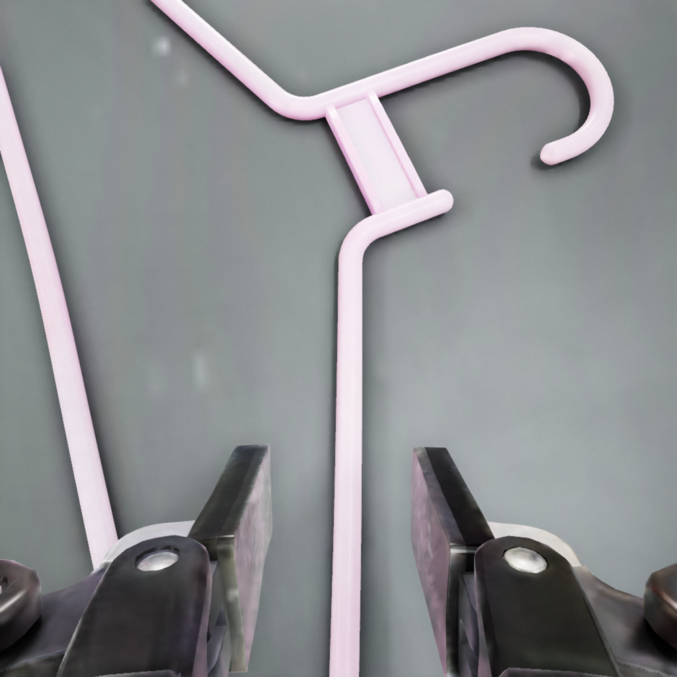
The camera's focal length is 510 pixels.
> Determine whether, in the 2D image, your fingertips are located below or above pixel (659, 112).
below
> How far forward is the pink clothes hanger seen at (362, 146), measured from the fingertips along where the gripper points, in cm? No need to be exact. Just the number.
7
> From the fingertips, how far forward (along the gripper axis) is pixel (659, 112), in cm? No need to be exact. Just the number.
9
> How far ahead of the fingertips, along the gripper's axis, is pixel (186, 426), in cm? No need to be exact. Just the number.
4
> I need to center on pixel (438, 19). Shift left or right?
right
